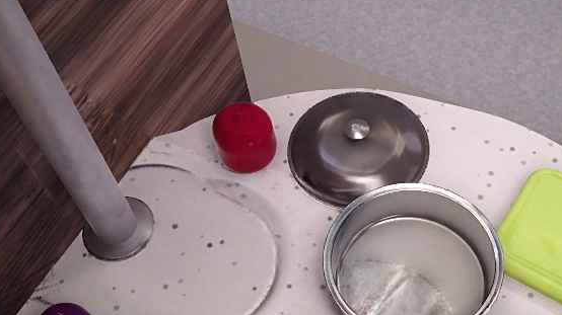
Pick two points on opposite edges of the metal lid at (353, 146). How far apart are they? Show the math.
True size ≈ 9.4 cm
Edges: (290, 169), (421, 122)
Size in pixels = sqrt((421 - 290)^2 + (169 - 122)^2) = 139 px
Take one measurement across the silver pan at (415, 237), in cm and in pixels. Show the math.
True size ≈ 9.5 cm
Edges: (322, 267), (494, 303)
Size in pixels = sqrt((494 - 322)^2 + (303 - 267)^2) = 176 px
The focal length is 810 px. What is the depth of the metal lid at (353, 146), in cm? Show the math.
Depth = focal length * true size / size in pixels = 810 * 9.4 / 139 = 54.8 cm
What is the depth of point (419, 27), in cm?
133.7
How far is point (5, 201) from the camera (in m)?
0.44
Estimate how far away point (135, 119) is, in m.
0.53
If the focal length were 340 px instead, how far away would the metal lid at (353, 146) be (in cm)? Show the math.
Depth = focal length * true size / size in pixels = 340 * 9.4 / 139 = 23.0 cm
